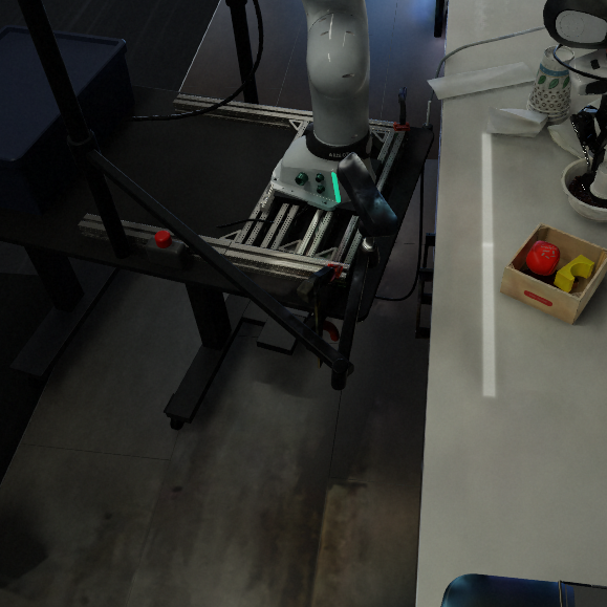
dist the red toy seen at (538, 255) to the paper sheet seen at (479, 83)	0.60 m
dist the yellow arch block seen at (579, 265) to the white folded napkin seen at (507, 118)	0.42 m
dist the surface at (377, 305) to the surface at (36, 301)	1.17 m
dist the surface at (166, 605) to the surface at (73, 361)	0.86 m
dist the surface at (48, 380) to the surface at (467, 155)	1.48 m
